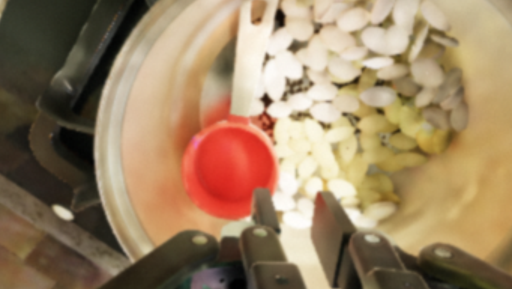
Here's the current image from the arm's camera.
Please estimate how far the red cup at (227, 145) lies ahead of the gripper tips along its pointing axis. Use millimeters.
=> 81 mm
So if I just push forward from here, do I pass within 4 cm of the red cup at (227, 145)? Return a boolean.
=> true
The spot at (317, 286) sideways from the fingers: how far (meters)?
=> right by 0.025 m
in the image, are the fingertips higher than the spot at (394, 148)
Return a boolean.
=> false
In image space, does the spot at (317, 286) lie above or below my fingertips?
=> below
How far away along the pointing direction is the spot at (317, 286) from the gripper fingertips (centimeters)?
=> 3.8 cm
